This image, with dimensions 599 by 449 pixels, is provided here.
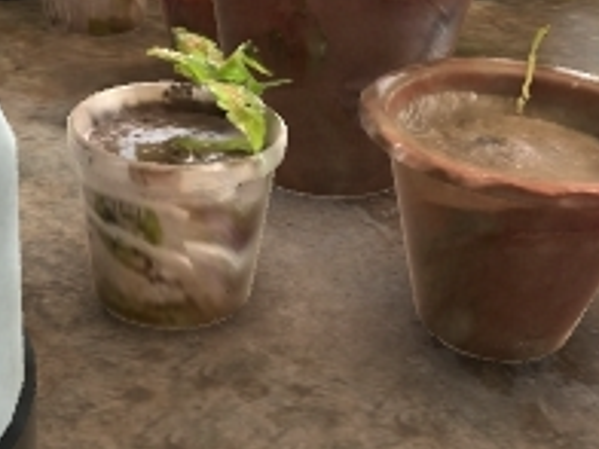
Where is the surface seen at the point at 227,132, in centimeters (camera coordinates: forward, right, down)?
(75.2, -4.8, -6.3)

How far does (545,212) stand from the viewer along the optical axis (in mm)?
629

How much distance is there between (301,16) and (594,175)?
24.6 cm

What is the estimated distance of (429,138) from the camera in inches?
29.02

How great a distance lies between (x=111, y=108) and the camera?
75.2 centimetres

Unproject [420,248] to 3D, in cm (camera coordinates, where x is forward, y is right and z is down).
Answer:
(70.3, 7.7, 1.5)

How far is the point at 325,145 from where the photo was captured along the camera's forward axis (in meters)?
0.876

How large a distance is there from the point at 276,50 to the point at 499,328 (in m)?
0.279

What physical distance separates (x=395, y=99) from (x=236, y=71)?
11.3cm

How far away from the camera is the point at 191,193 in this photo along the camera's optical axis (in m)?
0.667

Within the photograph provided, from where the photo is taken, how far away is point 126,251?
2.283ft

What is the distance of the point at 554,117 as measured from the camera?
78.0 cm

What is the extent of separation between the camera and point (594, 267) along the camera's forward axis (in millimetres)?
675
